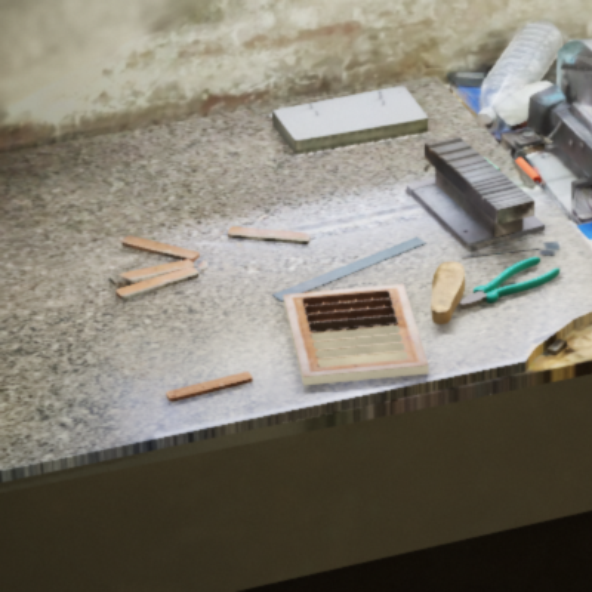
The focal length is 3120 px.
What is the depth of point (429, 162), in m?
4.861
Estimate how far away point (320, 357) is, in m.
4.448
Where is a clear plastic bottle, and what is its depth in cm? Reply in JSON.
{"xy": [524, 65], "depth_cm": 513.6}
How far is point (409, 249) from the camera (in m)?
4.716
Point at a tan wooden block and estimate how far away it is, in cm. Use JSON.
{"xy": [440, 305], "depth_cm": 453.3}
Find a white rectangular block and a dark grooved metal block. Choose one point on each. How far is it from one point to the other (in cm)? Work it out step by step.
White rectangular block: at (321, 122), depth ≈ 502.7 cm
Dark grooved metal block: at (506, 209), depth ≈ 468.7 cm
Gap across the image ≈ 33.0 cm
Depth gap = 502.7 - 468.7 = 34.0 cm
Straight-line distance = √(gap across the image² + depth gap²) = √(33.0² + 34.0²) = 47.4 cm
